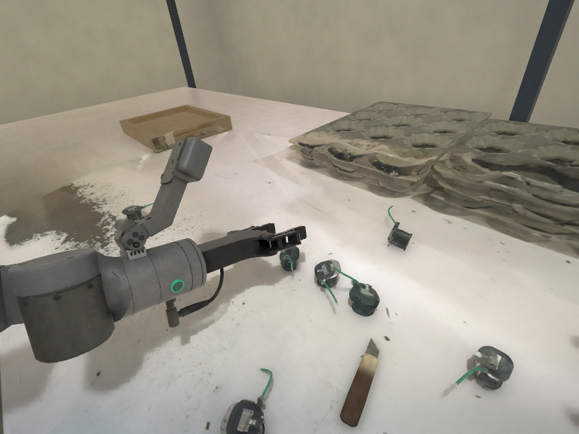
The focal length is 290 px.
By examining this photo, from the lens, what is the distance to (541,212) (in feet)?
1.624

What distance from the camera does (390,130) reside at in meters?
0.807

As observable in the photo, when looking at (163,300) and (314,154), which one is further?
(314,154)

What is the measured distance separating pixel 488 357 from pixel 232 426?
262mm

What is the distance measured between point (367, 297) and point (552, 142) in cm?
60.5

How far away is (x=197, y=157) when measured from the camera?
295 mm

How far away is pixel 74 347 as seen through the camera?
0.223m

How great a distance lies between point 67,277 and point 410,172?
1.840ft

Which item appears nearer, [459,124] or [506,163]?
[506,163]

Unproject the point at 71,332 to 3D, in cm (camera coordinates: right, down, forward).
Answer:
(-16.8, 8.9, 22.1)

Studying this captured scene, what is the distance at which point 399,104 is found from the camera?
999 mm

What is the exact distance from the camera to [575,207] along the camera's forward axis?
460 mm

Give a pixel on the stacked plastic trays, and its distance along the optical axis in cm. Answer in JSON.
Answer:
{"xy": [411, 139], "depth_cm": 74.1}

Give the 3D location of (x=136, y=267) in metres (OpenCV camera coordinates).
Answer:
(-0.139, 0.046, 0.262)

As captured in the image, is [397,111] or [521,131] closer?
[521,131]

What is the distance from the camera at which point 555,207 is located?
1.547 feet

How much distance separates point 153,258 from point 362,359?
0.250 meters

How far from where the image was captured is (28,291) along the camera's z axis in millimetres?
211

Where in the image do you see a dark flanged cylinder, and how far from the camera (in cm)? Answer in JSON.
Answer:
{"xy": [399, 241], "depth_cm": 46.9}
